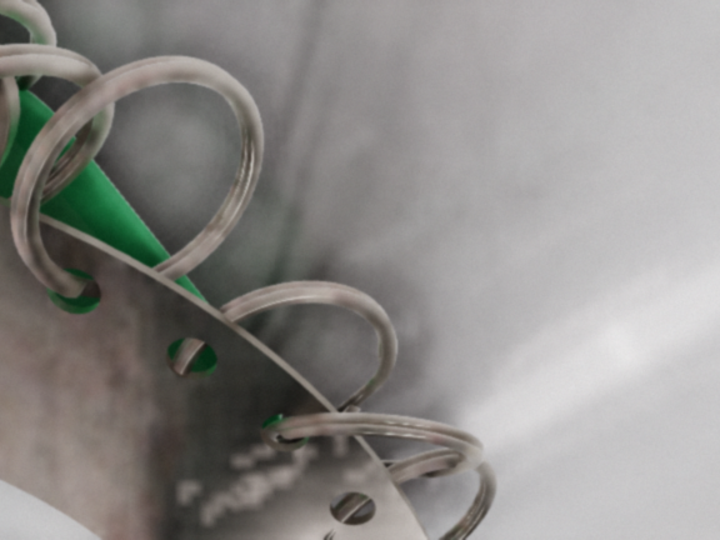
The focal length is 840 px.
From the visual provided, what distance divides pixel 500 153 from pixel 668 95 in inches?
0.64

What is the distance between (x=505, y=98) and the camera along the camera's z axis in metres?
0.081

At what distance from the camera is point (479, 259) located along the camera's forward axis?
9.0 cm

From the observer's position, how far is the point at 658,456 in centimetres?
10.4

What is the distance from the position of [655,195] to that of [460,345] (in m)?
0.027

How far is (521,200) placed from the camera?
86 millimetres

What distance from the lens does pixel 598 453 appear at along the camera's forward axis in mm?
104

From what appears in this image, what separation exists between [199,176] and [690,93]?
0.049 metres

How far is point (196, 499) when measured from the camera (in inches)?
2.98

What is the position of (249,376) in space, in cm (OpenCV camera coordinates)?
(-0.9, 0.9, 6.9)

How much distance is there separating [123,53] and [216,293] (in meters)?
0.028

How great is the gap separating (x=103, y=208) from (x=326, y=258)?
0.029 meters

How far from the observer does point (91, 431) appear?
0.072 m

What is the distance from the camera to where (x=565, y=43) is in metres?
0.078

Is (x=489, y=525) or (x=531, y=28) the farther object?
(x=489, y=525)

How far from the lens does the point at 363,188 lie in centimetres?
8.6

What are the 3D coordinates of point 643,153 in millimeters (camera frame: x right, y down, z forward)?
(28, -11, 83)

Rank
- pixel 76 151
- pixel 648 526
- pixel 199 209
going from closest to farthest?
pixel 76 151
pixel 199 209
pixel 648 526

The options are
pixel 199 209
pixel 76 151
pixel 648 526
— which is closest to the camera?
pixel 76 151

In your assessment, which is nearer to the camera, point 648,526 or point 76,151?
point 76,151

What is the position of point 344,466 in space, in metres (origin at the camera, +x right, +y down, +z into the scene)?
(-0.001, 0.017, 0.074)
